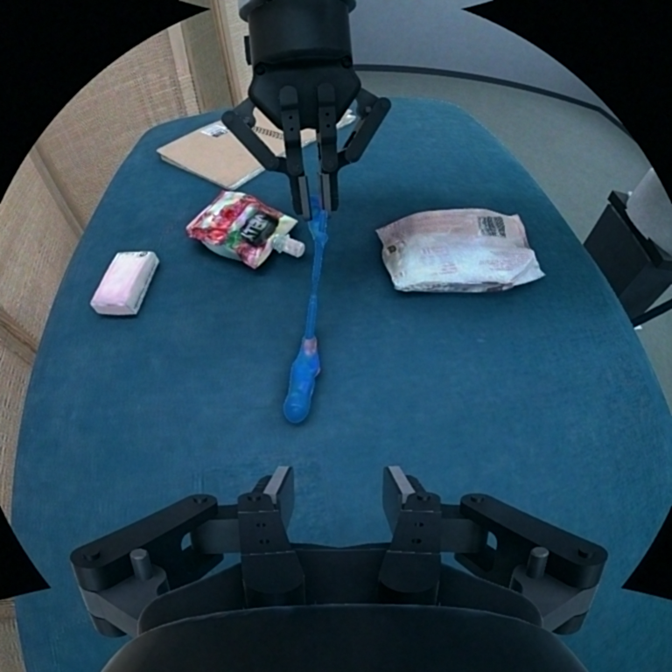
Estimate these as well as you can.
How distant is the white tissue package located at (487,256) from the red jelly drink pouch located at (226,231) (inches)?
The distance is about 10.8 inches.
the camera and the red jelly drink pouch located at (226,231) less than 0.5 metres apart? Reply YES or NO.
YES
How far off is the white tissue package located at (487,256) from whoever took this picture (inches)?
Close to 12.8 inches.
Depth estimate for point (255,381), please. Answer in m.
0.278 metres from the camera.
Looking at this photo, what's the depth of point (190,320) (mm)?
It's roughly 309 millimetres from the lens.
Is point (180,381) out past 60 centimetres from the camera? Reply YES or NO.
NO
